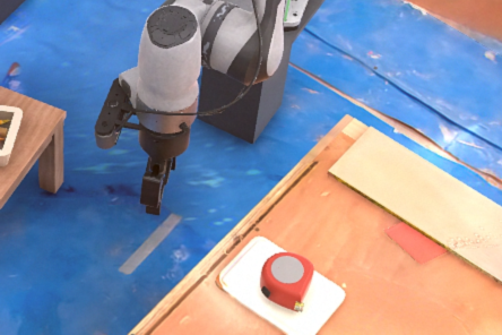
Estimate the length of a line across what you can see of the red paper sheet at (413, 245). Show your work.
True size ≈ 9.1 cm
Edges: (387, 228), (434, 258)
Apparent size = sqrt((434 - 387)^2 + (258 - 228)^2) = 56 px
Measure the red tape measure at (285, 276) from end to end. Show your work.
True size ≈ 8.1 cm
Edges: (277, 304), (293, 252)
Apparent size = sqrt((293 - 277)^2 + (304 - 252)^2) = 54 px
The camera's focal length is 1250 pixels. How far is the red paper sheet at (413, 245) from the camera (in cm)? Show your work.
Distance = focal length * true size / apparent size = 1250 * 9.1 / 56 = 203.1 cm
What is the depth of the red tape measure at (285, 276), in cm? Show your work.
Distance = focal length * true size / apparent size = 1250 * 8.1 / 54 = 187.5 cm
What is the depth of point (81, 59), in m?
2.639
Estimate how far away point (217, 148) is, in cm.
253.2
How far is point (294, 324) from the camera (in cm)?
187.2
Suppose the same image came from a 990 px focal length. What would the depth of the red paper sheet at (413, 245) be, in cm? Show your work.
Distance = focal length * true size / apparent size = 990 * 9.1 / 56 = 160.9 cm
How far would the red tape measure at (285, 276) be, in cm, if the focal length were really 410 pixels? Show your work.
Distance = focal length * true size / apparent size = 410 * 8.1 / 54 = 61.5 cm
